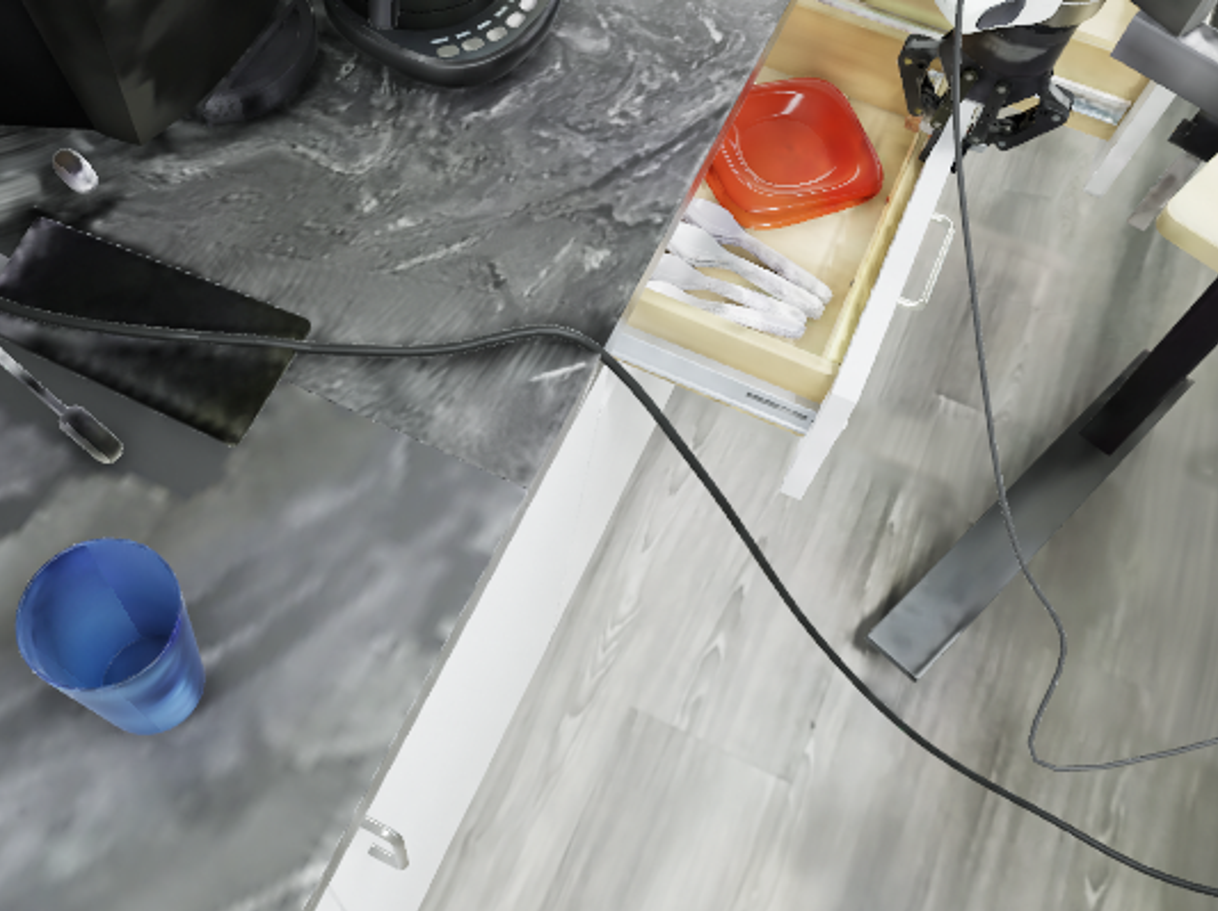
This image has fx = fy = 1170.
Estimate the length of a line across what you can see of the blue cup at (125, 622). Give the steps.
True size ≈ 7.8 cm
Endpoints: (76, 700), (164, 561)
Apparent size = √((164 - 76)² + (700 - 561)²) = 165 px
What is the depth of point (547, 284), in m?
0.817
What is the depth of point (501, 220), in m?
0.843
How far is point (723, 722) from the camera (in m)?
1.550
